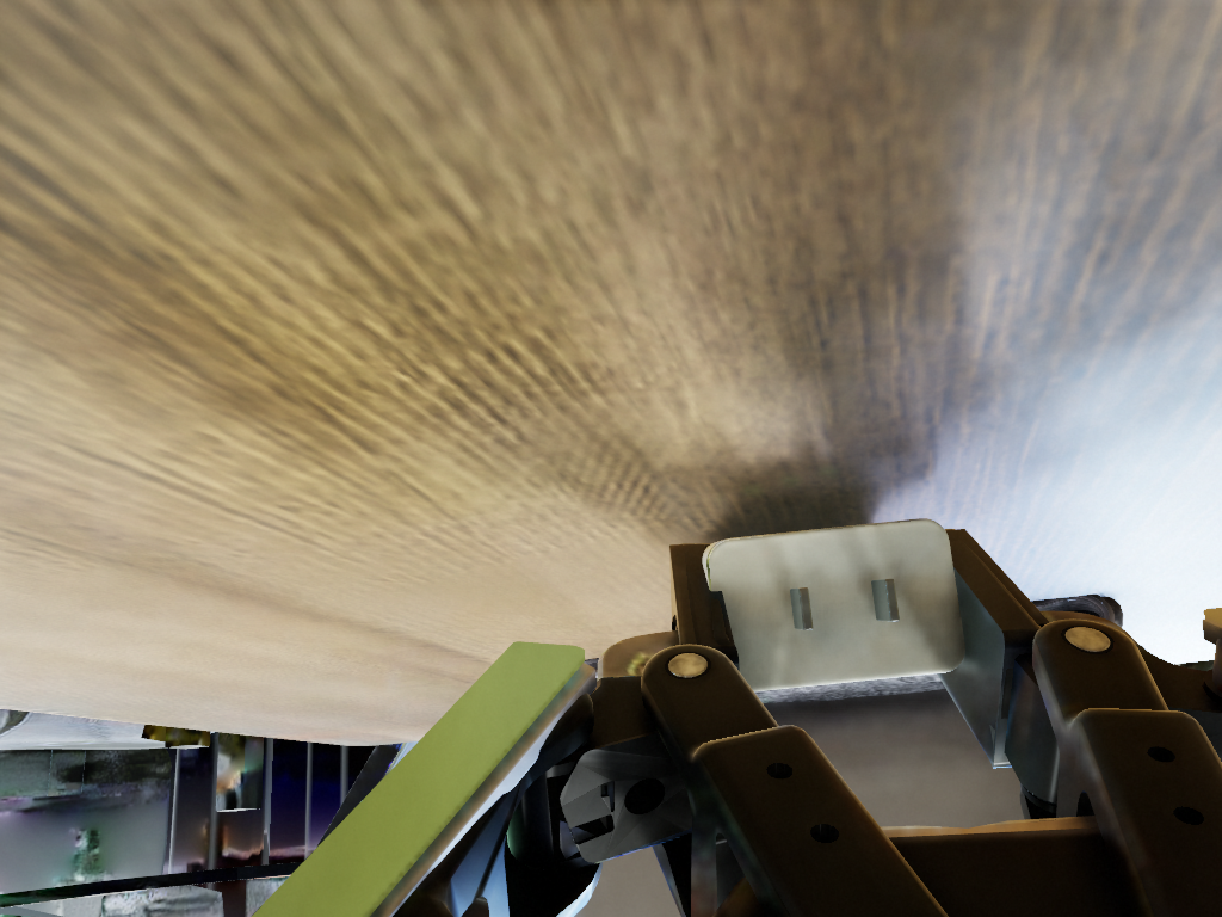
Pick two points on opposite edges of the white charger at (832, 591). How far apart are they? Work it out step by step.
Physical span ≈ 2.3 cm
Edges: (826, 527), (842, 682)
Span in the image = √((842 - 826)² + (682 - 527)²) = 156 px
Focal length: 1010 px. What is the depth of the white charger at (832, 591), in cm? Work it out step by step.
Depth = focal length · physical span / span in the image = 1010 · 2.3 / 156 = 14.9 cm
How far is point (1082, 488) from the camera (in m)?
0.184
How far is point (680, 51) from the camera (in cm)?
7.3
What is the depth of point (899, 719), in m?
0.305
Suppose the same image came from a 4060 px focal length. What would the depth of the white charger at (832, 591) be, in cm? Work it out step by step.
Depth = focal length · physical span / span in the image = 4060 · 2.3 / 156 = 59.9 cm
